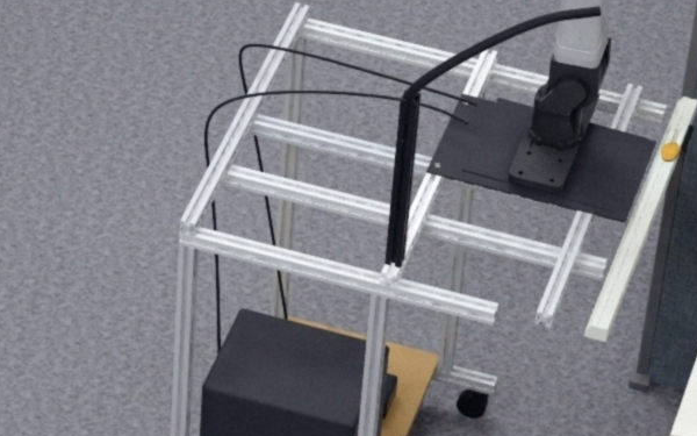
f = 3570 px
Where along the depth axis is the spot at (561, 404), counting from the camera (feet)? 16.6 ft
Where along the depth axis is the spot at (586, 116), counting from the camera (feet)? 14.8 ft
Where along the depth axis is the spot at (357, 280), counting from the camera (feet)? 14.1 ft
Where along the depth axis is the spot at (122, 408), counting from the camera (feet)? 16.4 ft
